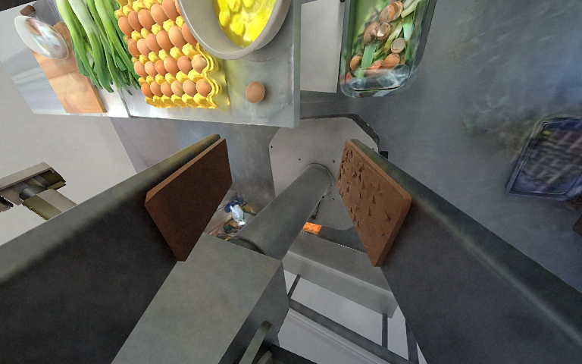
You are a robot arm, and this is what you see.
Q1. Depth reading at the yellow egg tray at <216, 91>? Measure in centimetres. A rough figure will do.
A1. 43

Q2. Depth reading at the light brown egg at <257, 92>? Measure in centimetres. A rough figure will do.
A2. 39

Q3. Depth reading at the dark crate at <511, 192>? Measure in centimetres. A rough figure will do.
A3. 83

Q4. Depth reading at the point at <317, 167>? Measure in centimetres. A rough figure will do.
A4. 89

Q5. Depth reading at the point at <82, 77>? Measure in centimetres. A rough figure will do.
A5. 77

